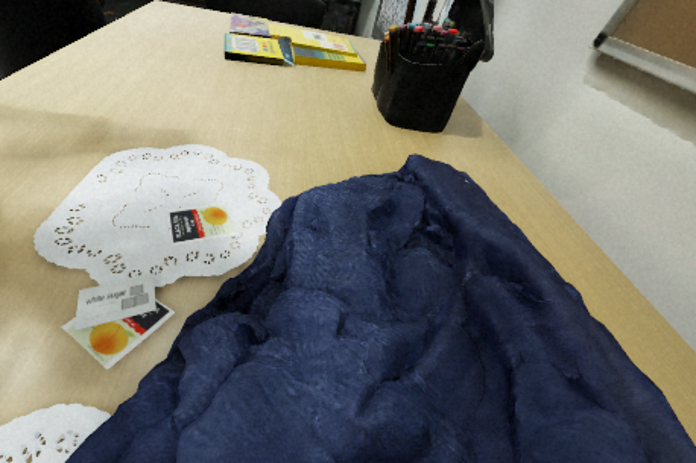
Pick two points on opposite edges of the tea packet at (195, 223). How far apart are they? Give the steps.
True size ≈ 6.3 cm
Endpoints: (170, 228), (230, 218)
Size in the image = √((230 − 170)² + (228 − 218)²) = 61 px
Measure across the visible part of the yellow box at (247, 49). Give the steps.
True size ≈ 16.9 cm
Endpoints: (223, 48), (291, 52)
Size in the image = √((291 − 223)² + (52 − 48)²) = 68 px
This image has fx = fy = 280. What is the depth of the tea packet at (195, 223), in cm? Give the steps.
Depth = focal length × true size ÷ size in the image = 280 × 6.3 ÷ 61 = 28.9 cm
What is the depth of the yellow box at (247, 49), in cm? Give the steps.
Depth = focal length × true size ÷ size in the image = 280 × 16.9 ÷ 68 = 69.6 cm
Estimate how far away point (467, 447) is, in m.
0.20
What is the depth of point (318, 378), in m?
0.19
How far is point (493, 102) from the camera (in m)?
0.69
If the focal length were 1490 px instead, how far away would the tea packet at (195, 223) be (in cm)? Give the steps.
Depth = focal length × true size ÷ size in the image = 1490 × 6.3 ÷ 61 = 153.9 cm
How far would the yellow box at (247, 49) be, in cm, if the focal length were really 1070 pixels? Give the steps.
Depth = focal length × true size ÷ size in the image = 1070 × 16.9 ÷ 68 = 265.9 cm
